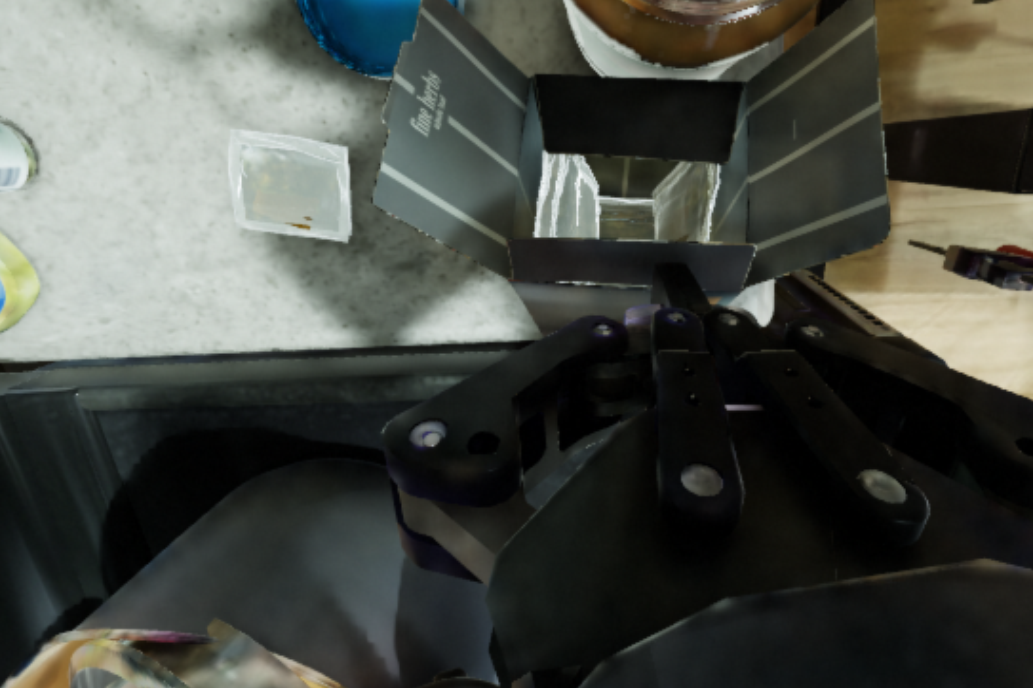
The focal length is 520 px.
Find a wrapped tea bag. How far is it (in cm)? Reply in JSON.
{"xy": [282, 168], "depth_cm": 33.1}
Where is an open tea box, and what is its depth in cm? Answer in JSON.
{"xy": [436, 109], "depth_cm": 16.0}
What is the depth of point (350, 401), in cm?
32.9
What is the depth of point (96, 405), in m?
0.34
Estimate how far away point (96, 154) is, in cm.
34.0
